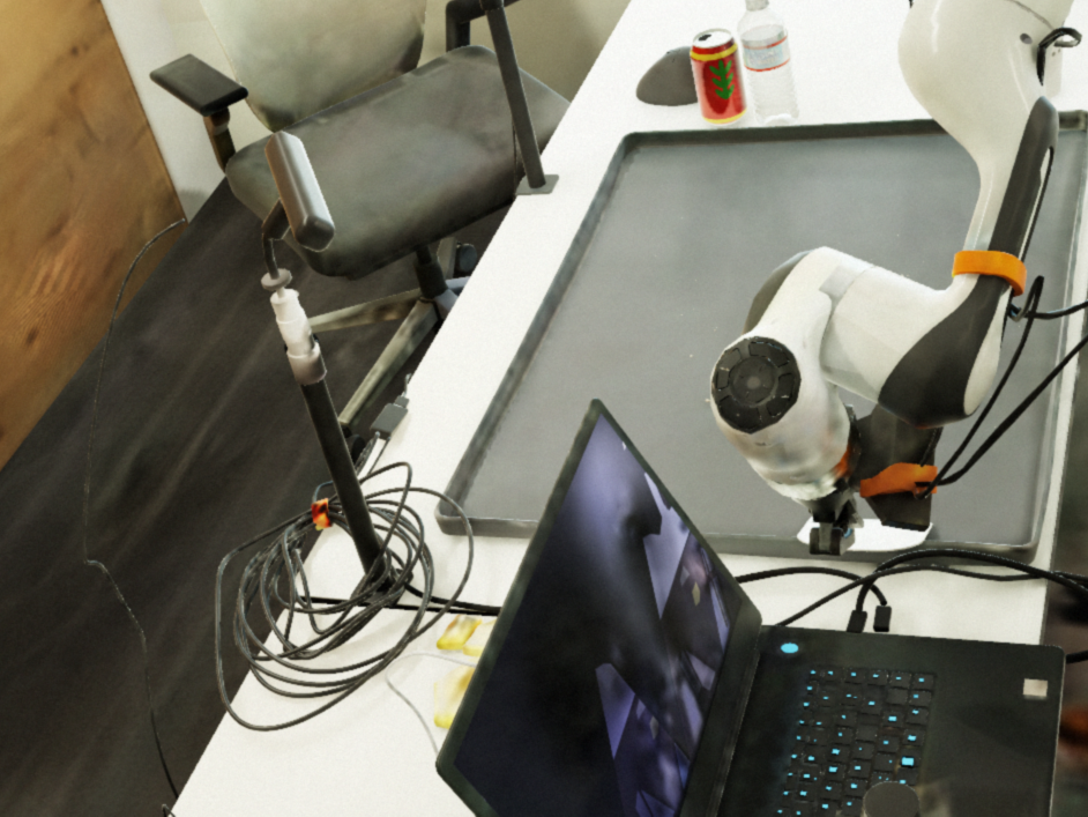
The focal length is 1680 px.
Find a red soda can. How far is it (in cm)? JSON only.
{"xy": [709, 44], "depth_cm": 229.6}
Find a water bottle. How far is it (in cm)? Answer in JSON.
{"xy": [770, 106], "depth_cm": 228.0}
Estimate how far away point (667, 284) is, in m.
2.07
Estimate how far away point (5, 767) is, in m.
2.78
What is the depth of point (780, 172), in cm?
221.5
